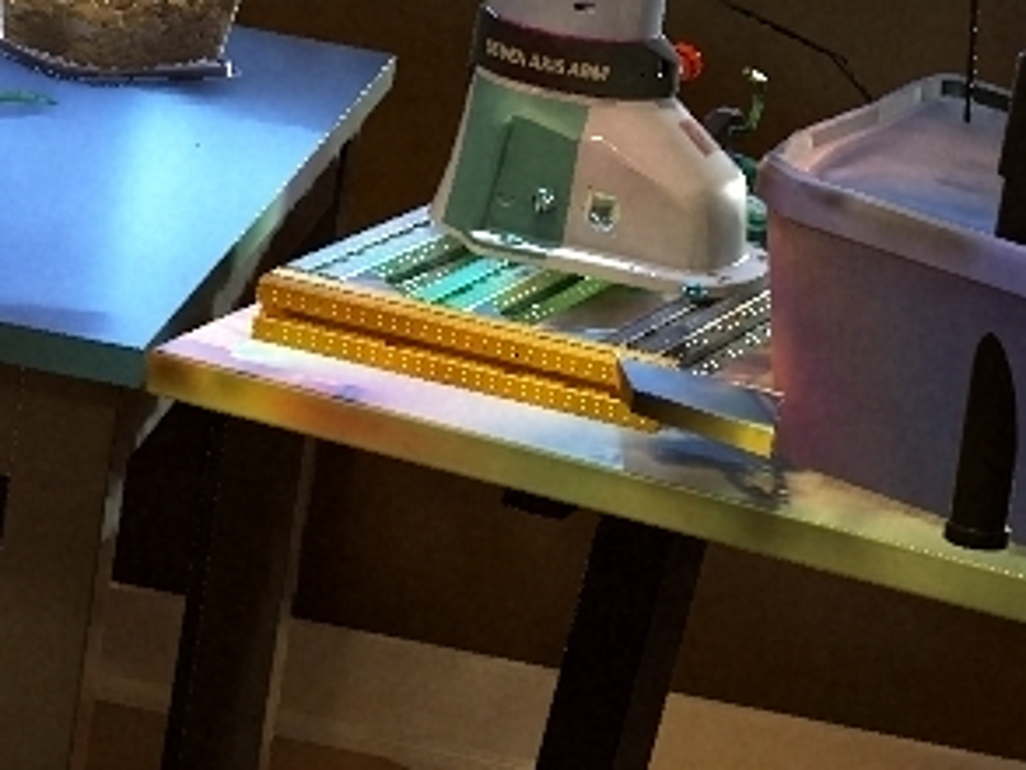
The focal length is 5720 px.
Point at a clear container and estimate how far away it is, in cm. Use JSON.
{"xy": [124, 29], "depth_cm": 401.6}
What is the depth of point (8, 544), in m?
3.431
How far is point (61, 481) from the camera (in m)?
3.417
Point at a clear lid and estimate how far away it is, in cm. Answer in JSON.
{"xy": [50, 68], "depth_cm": 402.2}
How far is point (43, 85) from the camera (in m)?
3.995
